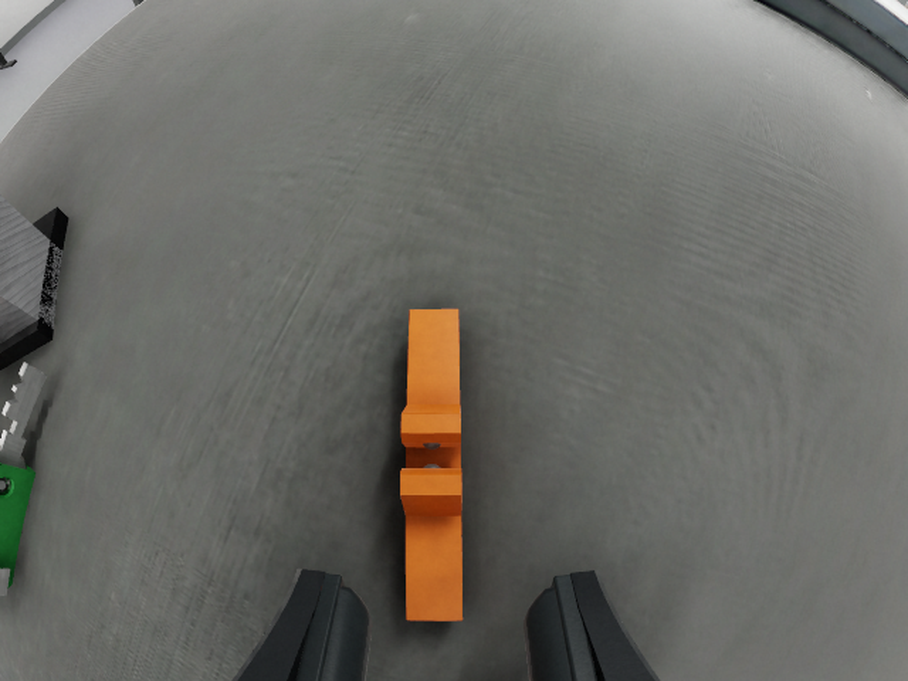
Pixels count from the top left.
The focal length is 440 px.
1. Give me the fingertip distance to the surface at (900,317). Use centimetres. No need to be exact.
The fingertips are 28 cm from the surface at (900,317).
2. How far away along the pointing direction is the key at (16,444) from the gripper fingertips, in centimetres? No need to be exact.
Close to 3 cm.
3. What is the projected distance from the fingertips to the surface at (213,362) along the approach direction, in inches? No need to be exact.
3 in from the fingertips.
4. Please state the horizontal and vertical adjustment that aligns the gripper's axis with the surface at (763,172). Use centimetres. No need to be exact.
The alignment correction needed for the surface at (763,172) in gripper coordinates is 18 cm right and 11 cm up.
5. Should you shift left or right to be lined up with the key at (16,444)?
I'm going with left.
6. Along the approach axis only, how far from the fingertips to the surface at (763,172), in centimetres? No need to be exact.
It's 15 cm.
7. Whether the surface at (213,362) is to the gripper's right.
no
